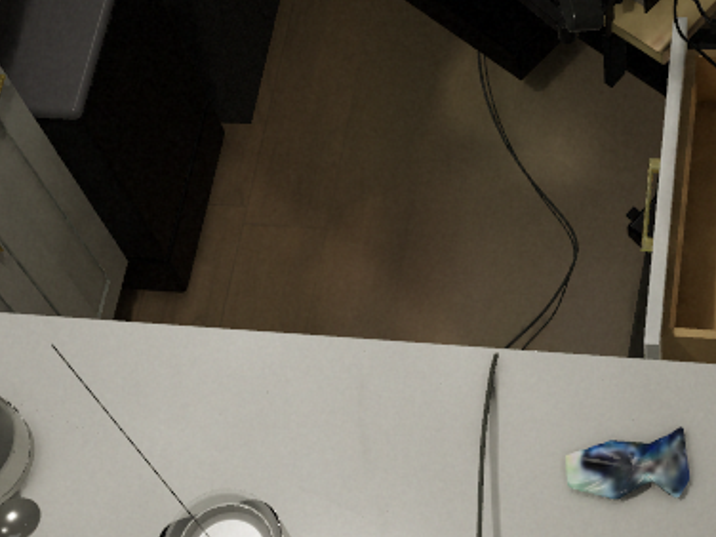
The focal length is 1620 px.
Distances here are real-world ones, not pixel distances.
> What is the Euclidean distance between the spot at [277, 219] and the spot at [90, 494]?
1.34 meters
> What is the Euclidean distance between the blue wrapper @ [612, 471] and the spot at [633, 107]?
1.50 meters
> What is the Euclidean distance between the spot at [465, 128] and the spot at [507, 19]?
0.27 meters
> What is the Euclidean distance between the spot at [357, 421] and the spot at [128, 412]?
0.31 meters
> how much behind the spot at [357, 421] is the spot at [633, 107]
1.26 meters
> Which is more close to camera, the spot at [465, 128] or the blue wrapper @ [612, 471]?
the blue wrapper @ [612, 471]
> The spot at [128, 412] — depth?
2.13 meters
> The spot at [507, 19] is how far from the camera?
3.19 meters
